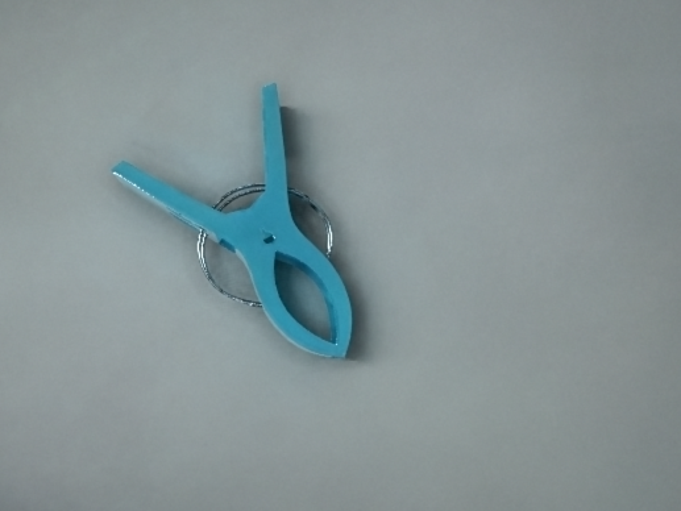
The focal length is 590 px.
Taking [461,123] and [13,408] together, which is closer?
[13,408]

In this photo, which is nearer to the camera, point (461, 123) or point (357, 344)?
point (357, 344)

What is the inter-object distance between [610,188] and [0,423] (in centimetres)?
30.4

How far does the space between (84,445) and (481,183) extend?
216mm

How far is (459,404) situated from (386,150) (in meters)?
0.127

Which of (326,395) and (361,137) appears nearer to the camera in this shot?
(326,395)

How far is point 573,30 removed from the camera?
31.4 cm

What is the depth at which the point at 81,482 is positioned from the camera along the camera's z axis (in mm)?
244

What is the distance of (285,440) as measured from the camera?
0.845 feet

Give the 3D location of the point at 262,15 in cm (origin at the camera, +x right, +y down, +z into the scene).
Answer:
(-3.7, -11.6, 29.0)

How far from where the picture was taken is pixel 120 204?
26.5cm

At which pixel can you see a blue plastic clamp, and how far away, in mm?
(232,229), 247 mm

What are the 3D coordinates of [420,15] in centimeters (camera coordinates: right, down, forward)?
(4.1, -12.2, 30.3)

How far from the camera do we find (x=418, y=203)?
0.285 m

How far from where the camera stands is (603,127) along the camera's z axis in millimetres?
307

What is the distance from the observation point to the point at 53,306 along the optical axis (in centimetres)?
25.4

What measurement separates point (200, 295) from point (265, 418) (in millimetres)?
61

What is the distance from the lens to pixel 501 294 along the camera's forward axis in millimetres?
283
